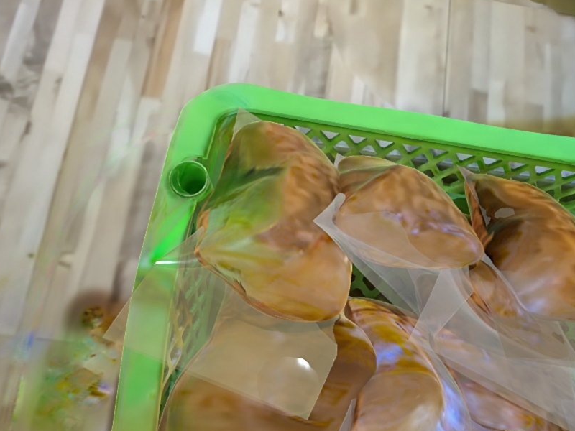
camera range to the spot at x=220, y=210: 11.6 inches
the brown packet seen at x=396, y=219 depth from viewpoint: 11.0 inches
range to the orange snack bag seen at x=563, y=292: 11.5 inches
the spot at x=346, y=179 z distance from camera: 12.4 inches
